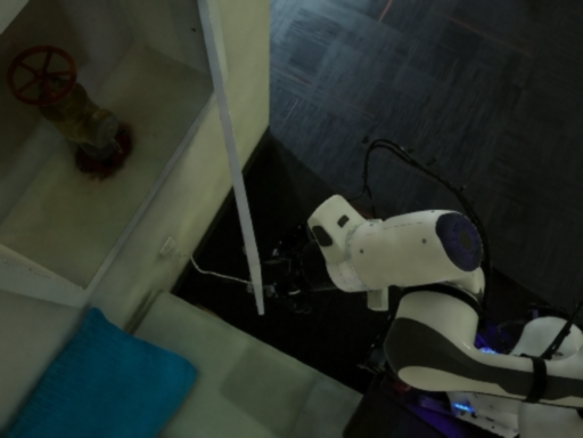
Edge to edge, how wide is the red handwheel?
A: 8.3 inches
B: 5.3 inches
C: 13.1 inches
D: 3.3 inches
=> B
How far from the camera would you say the red handwheel is?
A: 21.3 inches
B: 12.8 inches
C: 35.6 inches
=> C
